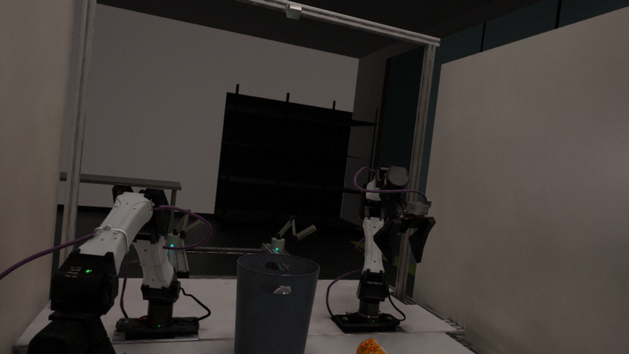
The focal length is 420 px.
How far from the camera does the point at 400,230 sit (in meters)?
1.137

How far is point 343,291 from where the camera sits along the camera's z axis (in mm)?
1612

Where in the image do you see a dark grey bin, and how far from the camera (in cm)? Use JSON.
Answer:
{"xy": [257, 305], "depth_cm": 88.4}

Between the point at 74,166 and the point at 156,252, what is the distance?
19.06 inches

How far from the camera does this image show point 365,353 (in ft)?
3.247

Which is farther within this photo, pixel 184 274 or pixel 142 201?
pixel 184 274

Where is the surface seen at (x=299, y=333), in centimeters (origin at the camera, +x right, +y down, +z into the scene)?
(-3.3, 34.2, 91.5)

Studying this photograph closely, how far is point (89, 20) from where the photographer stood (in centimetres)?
117.6

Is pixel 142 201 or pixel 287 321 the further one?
pixel 287 321

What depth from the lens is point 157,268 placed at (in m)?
0.960

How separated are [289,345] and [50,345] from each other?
476mm

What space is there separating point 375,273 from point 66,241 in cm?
90.9

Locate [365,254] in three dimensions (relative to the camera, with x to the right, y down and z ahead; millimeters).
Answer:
(163, 244, 1324)

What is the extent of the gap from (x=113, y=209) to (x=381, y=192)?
593 millimetres

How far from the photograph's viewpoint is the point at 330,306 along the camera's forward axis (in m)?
1.415

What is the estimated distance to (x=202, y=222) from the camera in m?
1.727

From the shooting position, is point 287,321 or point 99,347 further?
point 287,321

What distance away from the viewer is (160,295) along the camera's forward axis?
1.036 meters
